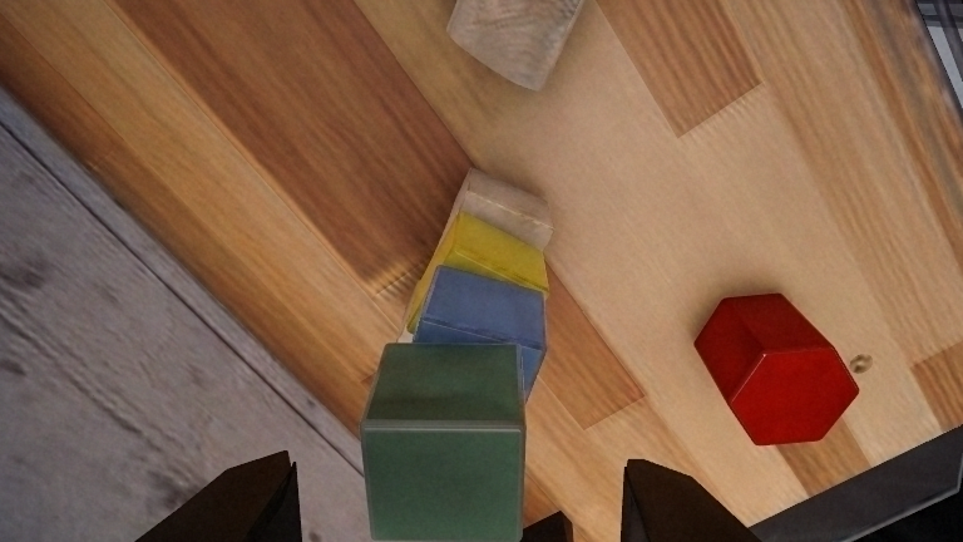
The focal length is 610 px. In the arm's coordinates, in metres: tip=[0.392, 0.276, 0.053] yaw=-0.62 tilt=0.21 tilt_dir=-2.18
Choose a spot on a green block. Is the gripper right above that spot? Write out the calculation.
Green block: at (460, 424)
Where the gripper would land: (461, 479)
Offset right in the picture: about 0.000 m
Offset up in the picture: about 0.012 m
Picture right, in the arm's axes = (cos(yaw), sin(yaw)) = (cos(-0.62), sin(-0.62)) = (0.814, -0.581)
Picture up, in the arm's axes = (-sin(yaw), cos(yaw)) = (0.581, 0.814)
Move = offset right * picture right + offset up * picture up = 0.000 * (0.814, -0.581) + 0.012 * (0.581, 0.814) = (0.007, 0.010) m
New position = tip + move = (0.392, 0.276) + (0.007, 0.010) = (0.399, 0.286) m
Distance to move = sqrt(0.007^2 + 0.010^2) = 0.012 m
Lined up (within 0.02 m)? 0.012 < 0.02, so yes
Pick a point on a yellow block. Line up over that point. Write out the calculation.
Yellow block: at (478, 247)
Where the gripper would land: (461, 479)
Offset right in the picture: about 0.003 m
Offset up in the picture: about 0.020 m
Picture right, in the arm's axes = (cos(yaw), sin(yaw)) = (cos(-0.62), sin(-0.62)) = (0.814, -0.581)
Picture up, in the arm's axes = (-sin(yaw), cos(yaw)) = (0.581, 0.814)
Move = offset right * picture right + offset up * picture up = 0.003 * (0.814, -0.581) + 0.020 * (0.581, 0.814) = (0.014, 0.015) m
New position = tip + move = (0.392, 0.276) + (0.014, 0.015) = (0.406, 0.291) m
Distance to move = sqrt(0.014^2 + 0.015^2) = 0.021 m
Already lined up (within 0.02 m)? 0.021 >= 0.02, so no
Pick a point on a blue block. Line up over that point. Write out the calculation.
Blue block: at (480, 315)
Where the gripper would land: (461, 479)
Offset right in the picture: about 0.003 m
Offset up in the picture: about 0.015 m
Picture right, in the arm's axes = (cos(yaw), sin(yaw)) = (cos(-0.62), sin(-0.62)) = (0.814, -0.581)
Picture up, in the arm's axes = (-sin(yaw), cos(yaw)) = (0.581, 0.814)
Move = offset right * picture right + offset up * picture up = 0.003 * (0.814, -0.581) + 0.015 * (0.581, 0.814) = (0.011, 0.010) m
New position = tip + move = (0.392, 0.276) + (0.011, 0.010) = (0.403, 0.286) m
Distance to move = sqrt(0.011^2 + 0.010^2) = 0.015 m
Already lined up (within 0.02 m)? 0.015 < 0.02, so yes
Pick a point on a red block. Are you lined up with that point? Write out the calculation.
Red block: at (763, 346)
Where the gripper would land: (461, 479)
Offset right in the picture: about 0.093 m
Offset up in the picture: about -0.021 m, after correcting for the viewing angle (in raw pixels, the point is above the landing spot)
Picture right, in the arm's axes = (cos(yaw), sin(yaw)) = (cos(-0.62), sin(-0.62)) = (0.814, -0.581)
Picture up, in the arm's axes = (-sin(yaw), cos(yaw)) = (0.581, 0.814)
Move = offset right * picture right + offset up * picture up = 0.093 * (0.814, -0.581) + (-0.021) * (0.581, 0.814) = (0.064, -0.071) m
New position = tip + move = (0.392, 0.276) + (0.064, -0.071) = (0.456, 0.205) m
Distance to move = sqrt(0.064^2 + (-0.071)^2) = 0.096 m
Lined up (within 0.02 m)? 0.096 >= 0.02, so no
